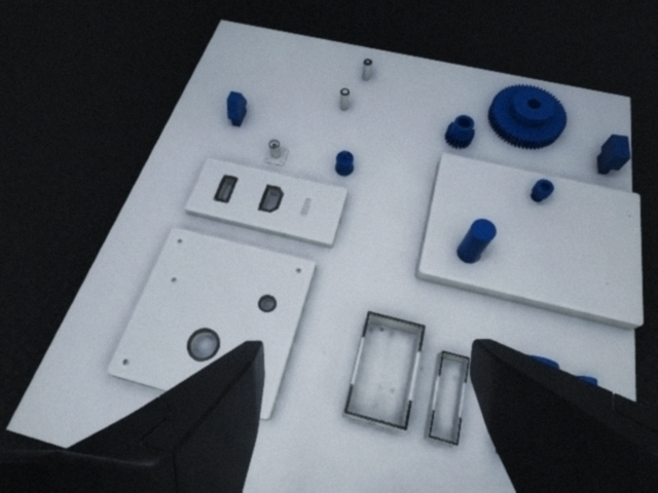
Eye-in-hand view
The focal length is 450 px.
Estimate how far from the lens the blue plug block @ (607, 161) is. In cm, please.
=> 35.1 centimeters
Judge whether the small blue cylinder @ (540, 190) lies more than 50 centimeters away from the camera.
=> No
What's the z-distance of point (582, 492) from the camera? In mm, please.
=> 69 millimeters
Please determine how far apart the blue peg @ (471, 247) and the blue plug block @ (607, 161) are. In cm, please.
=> 14.7 centimeters
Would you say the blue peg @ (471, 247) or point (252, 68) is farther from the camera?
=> Point (252, 68)
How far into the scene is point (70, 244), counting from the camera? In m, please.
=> 0.347 meters
